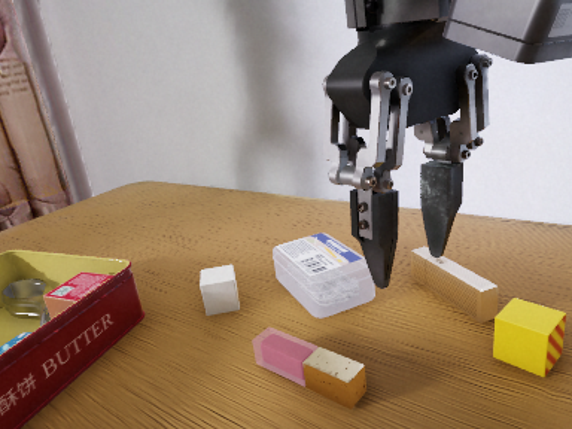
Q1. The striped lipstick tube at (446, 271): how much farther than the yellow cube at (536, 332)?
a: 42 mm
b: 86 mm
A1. b

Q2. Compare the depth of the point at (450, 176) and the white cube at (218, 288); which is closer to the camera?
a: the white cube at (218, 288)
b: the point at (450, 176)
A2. b

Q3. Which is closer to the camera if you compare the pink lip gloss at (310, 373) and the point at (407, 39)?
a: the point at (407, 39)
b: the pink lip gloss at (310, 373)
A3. a

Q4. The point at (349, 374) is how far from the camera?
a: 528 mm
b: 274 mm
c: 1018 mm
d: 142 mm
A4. b

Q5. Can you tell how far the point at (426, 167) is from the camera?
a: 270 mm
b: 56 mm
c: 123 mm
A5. a

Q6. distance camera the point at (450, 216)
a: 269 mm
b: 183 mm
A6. a

